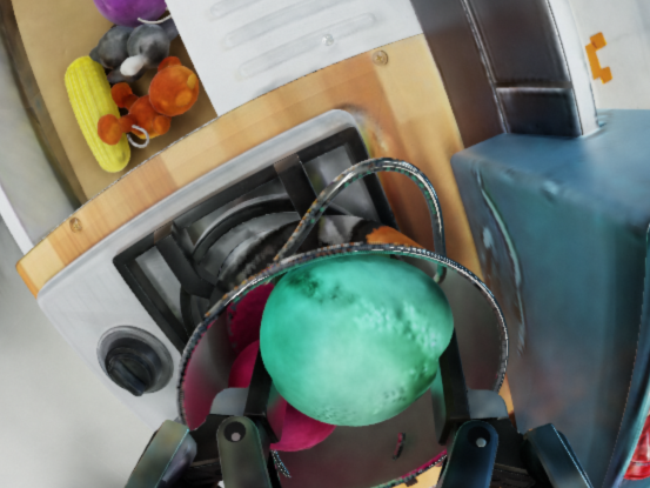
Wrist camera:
If you stretched a string from the green ball at pixel (323, 362) straight to the orange plush at pixel (168, 94), how long would it be? Report lengths in inches. No need to be exact. Answer in a sentence. The segment joining the green ball at pixel (323, 362) and the orange plush at pixel (168, 94) has a length of 8 inches.
Estimate the distance that separates the stove knob at pixel (134, 366) and the grey plush toy at pixel (122, 55). Report lengths in inches. No need to be exact. Answer in a sentence. The 3D distance between the stove knob at pixel (134, 366) and the grey plush toy at pixel (122, 55) comes to 8 inches.
Distance from camera to the stove knob at pixel (134, 366) minus distance to the green ball at pixel (323, 362): what is it? Report lengths in inches. No need to be exact. Answer in a sentence. Relative to the camera, the stove knob at pixel (134, 366) is deeper than the green ball at pixel (323, 362) by 3 inches.
